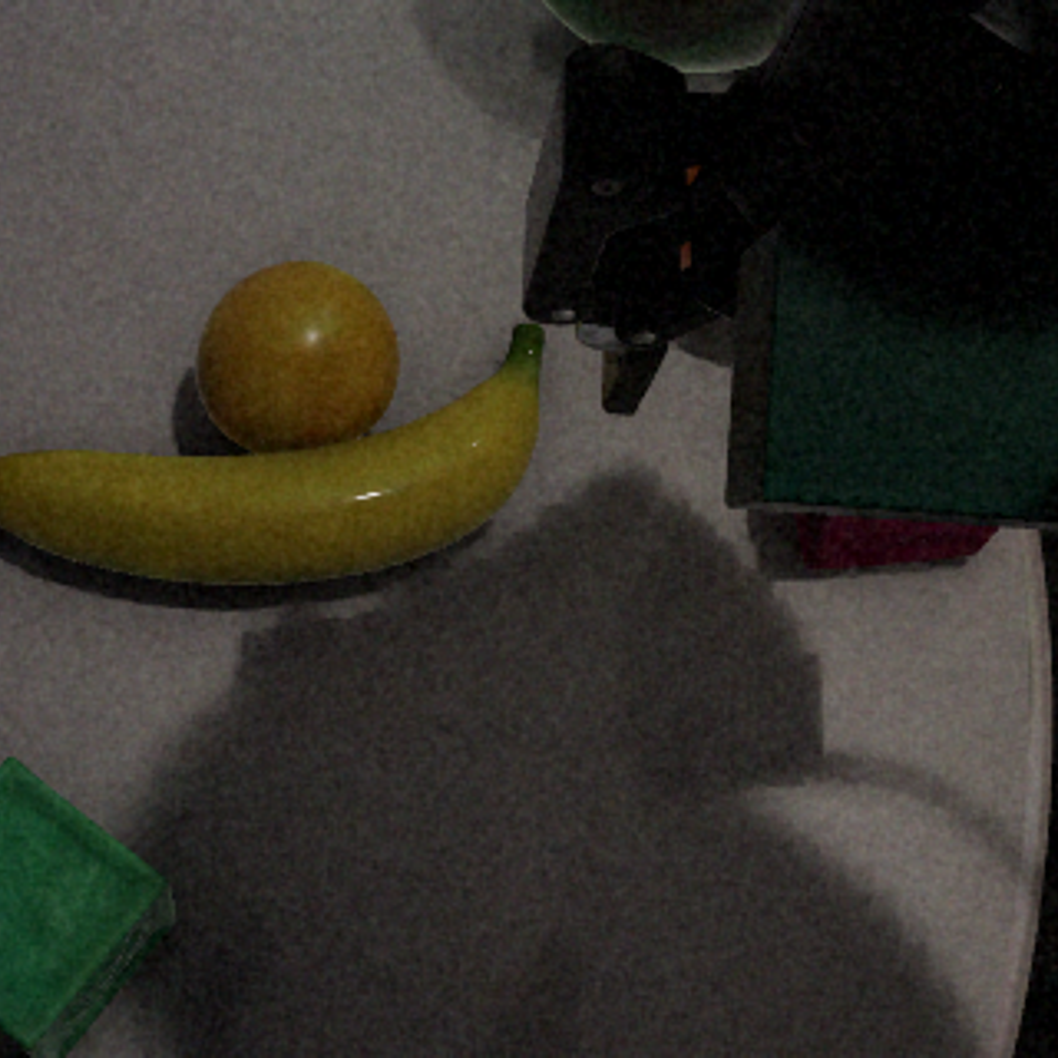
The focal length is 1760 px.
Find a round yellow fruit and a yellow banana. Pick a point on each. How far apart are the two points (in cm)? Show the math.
Round yellow fruit: pixel (285, 388), depth ≈ 50.6 cm
Yellow banana: pixel (454, 481), depth ≈ 51.4 cm
Offset across the image ≈ 5.6 cm
Depth offset = 51.4 - 50.6 = 0.8 cm
Total distance = √(offset across the image² + depth offset²) = √(5.6² + 0.8²) = 5.7 cm
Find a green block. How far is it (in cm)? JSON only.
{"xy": [51, 943], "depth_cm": 44.2}
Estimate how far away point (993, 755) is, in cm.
52.2
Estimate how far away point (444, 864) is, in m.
0.506
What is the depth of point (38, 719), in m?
0.519
